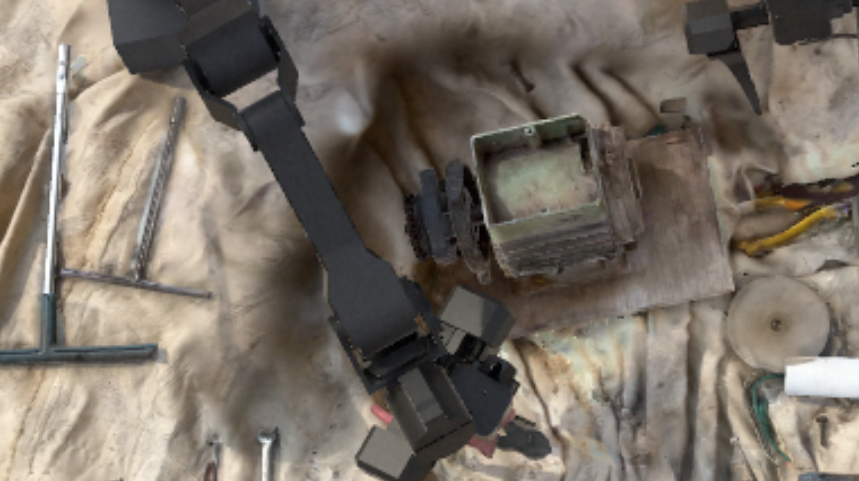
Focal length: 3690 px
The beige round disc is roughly 0.3 ft across.
